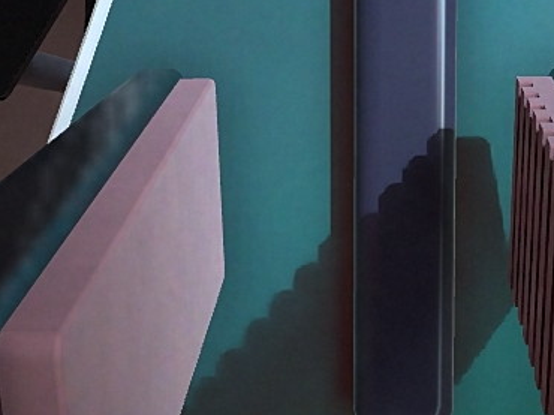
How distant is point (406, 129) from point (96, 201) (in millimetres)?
49

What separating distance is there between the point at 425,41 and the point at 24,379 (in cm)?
7.0

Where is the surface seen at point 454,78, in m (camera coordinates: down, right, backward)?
(-0.013, 0.017, -0.118)

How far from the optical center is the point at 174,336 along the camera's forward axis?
8.6cm

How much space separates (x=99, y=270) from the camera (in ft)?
0.210

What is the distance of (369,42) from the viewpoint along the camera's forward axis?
4.61 inches

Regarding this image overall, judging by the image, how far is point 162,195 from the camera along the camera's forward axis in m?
0.082

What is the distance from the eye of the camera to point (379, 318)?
0.388ft

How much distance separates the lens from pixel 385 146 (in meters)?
0.117

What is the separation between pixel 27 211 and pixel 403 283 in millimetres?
55

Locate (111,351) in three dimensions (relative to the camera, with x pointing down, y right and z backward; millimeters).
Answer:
(8, -9, -66)

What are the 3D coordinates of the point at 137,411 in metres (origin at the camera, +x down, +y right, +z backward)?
(0.012, -0.008, -0.073)

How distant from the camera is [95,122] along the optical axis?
91 millimetres

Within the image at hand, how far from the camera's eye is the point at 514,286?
107 mm

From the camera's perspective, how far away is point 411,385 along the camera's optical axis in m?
0.118
